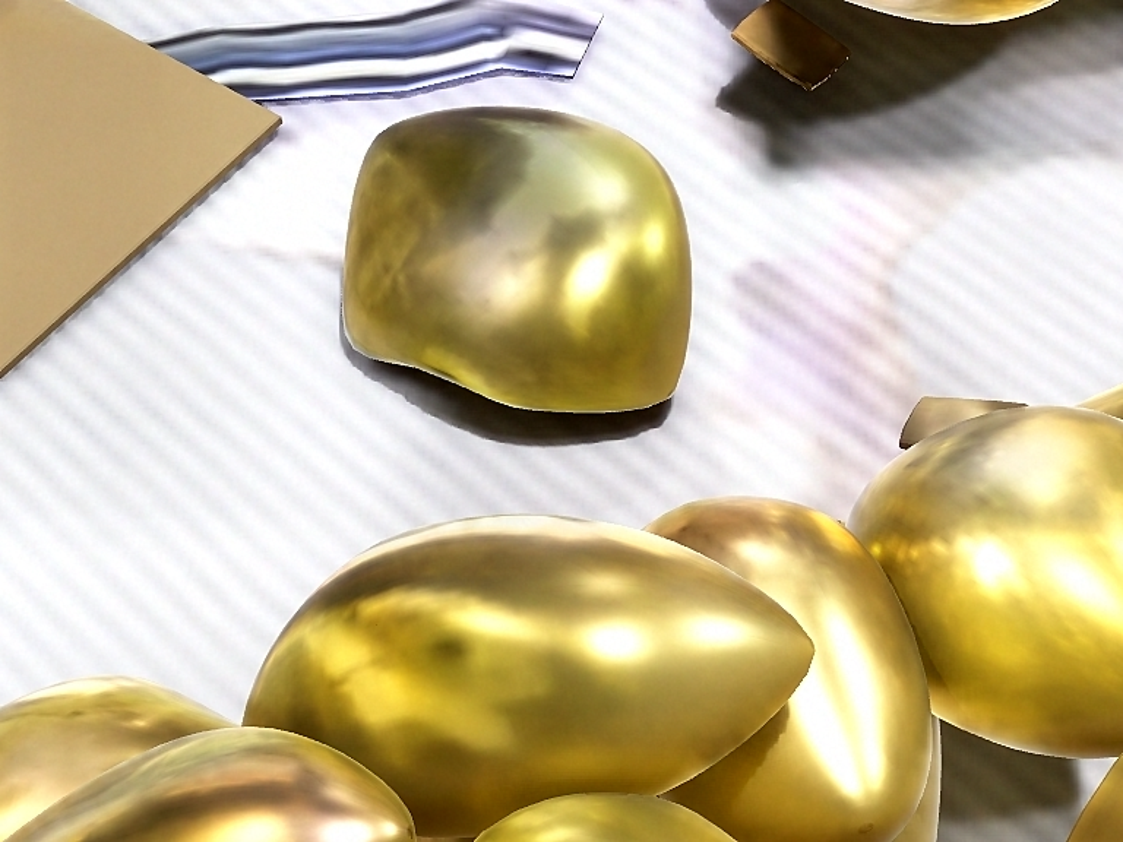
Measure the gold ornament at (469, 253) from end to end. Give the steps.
True size ≈ 7.5 cm
Endpoints: (345, 245), (691, 270)
Size in the image = √((691 − 345)² + (270 − 245)²) = 347 px
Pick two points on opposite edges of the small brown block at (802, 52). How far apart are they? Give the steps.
True size ≈ 2.3 cm
Endpoints: (749, 14), (833, 74)
Size in the image = √((833 − 749)² + (74 − 14)²) = 103 px
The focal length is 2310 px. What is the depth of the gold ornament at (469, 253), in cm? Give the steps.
Depth = focal length × true size ÷ size in the image = 2310 × 7.5 ÷ 347 = 49.9 cm
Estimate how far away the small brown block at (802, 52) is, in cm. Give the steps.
Depth = focal length × true size ÷ size in the image = 2310 × 2.3 ÷ 103 = 51.6 cm
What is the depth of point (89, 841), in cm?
30.5
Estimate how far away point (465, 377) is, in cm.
46.3
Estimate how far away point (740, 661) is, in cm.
31.2
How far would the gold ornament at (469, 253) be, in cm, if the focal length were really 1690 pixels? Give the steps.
Depth = focal length × true size ÷ size in the image = 1690 × 7.5 ÷ 347 = 36.5 cm
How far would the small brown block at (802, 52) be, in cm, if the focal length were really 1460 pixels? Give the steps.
Depth = focal length × true size ÷ size in the image = 1460 × 2.3 ÷ 103 = 32.6 cm
